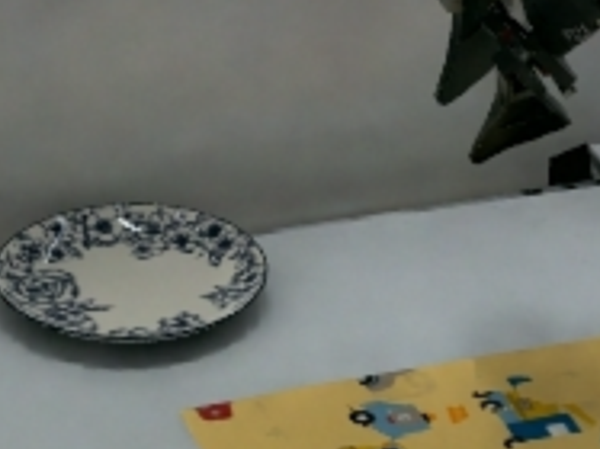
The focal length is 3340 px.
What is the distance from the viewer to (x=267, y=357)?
2.579 m

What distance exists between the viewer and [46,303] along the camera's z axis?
2637mm

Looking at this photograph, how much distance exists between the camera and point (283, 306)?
2.648 m

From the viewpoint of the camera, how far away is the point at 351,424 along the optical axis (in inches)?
98.04

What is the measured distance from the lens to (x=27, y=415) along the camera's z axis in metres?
2.503

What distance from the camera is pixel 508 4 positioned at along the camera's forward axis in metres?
2.387

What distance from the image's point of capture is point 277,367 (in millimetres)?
2566

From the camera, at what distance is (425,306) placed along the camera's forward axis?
2.650 meters
